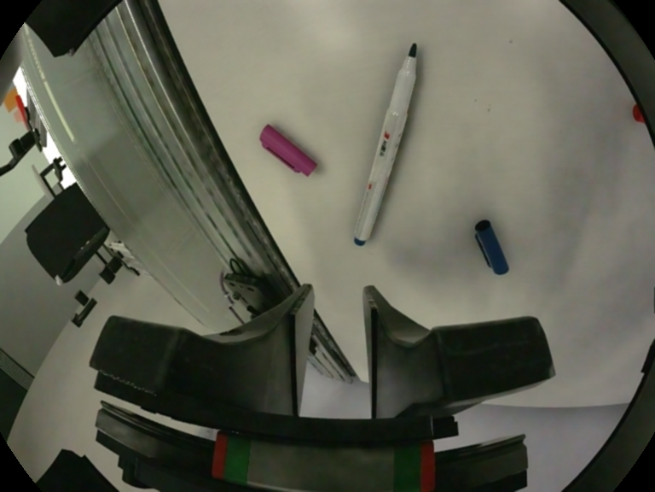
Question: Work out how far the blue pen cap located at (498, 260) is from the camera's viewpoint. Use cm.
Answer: It's 14.0 cm away.

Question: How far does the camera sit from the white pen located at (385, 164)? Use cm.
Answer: Somewhere near 13.2 cm.

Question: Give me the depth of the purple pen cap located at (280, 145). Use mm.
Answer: That's 150 mm.

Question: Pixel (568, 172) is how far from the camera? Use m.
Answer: The camera is 0.092 m from pixel (568, 172).

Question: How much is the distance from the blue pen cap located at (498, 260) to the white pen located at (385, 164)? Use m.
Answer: Approximately 0.095 m.

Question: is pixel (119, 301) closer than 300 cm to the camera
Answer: yes

